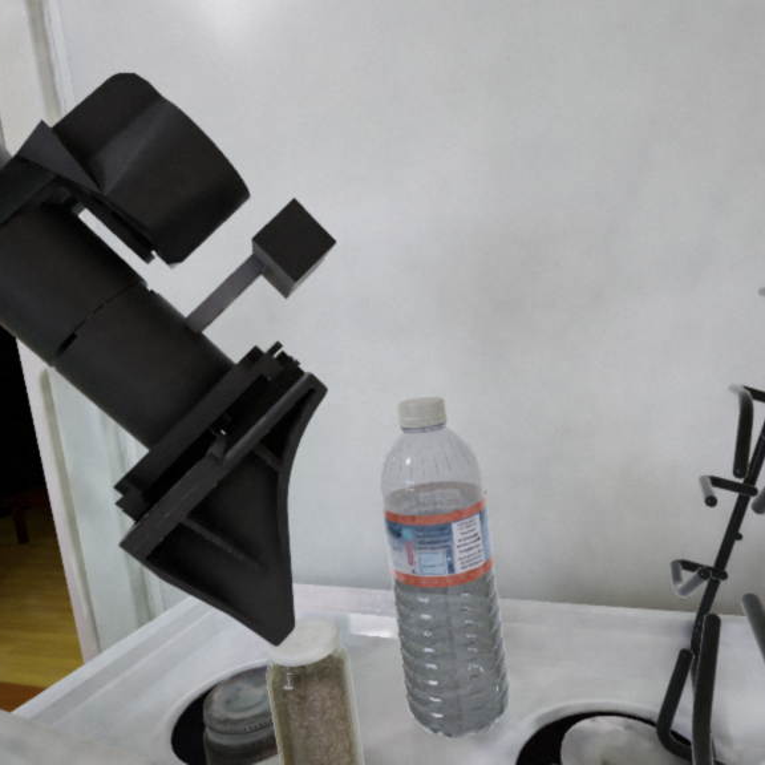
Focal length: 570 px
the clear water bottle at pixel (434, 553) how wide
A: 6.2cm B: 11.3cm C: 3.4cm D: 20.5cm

A

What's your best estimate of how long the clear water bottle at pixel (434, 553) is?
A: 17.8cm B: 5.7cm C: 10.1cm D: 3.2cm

A

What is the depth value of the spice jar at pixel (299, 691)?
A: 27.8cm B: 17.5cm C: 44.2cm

A

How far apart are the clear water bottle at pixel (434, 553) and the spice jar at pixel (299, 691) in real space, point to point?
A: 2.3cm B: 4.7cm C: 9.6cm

C

